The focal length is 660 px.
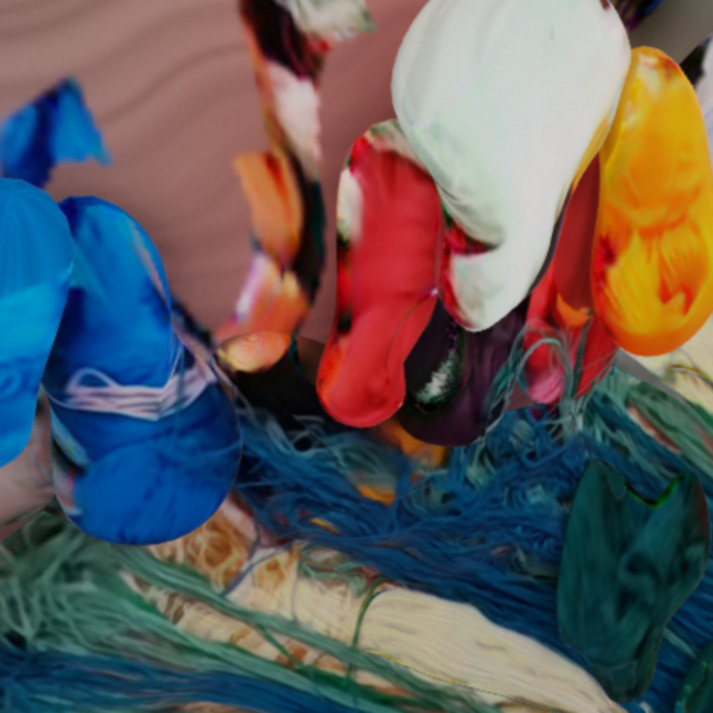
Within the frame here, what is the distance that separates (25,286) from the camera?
22.5 centimetres

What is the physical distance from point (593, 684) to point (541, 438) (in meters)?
0.22

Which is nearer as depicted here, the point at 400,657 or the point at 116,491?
the point at 116,491

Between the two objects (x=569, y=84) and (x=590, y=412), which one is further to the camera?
(x=590, y=412)

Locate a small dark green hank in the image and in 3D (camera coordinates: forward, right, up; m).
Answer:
(631, 554), at (0.492, 0.200, -0.143)

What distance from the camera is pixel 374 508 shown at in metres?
0.38

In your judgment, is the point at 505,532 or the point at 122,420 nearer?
the point at 122,420

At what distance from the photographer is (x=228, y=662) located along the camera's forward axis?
0.41 m

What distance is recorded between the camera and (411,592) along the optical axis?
475mm

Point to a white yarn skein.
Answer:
(496,137)

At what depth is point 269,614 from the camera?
16.39 inches

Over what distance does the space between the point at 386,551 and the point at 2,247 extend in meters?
0.31

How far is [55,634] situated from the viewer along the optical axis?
0.34 m

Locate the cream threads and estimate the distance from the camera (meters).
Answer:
(403, 622), 0.471 meters

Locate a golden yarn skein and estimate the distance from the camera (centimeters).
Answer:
[659, 259], 32.4 centimeters

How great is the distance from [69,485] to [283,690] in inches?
8.78

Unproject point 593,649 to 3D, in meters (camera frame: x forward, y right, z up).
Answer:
(0.495, 0.172, -0.212)

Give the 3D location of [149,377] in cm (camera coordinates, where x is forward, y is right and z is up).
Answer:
(26.8, -8.4, -0.8)

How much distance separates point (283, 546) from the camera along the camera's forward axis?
409 mm

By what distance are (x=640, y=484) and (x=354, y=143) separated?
1.271ft

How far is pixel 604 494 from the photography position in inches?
18.89

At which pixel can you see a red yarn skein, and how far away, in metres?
(394,282), 0.289 metres
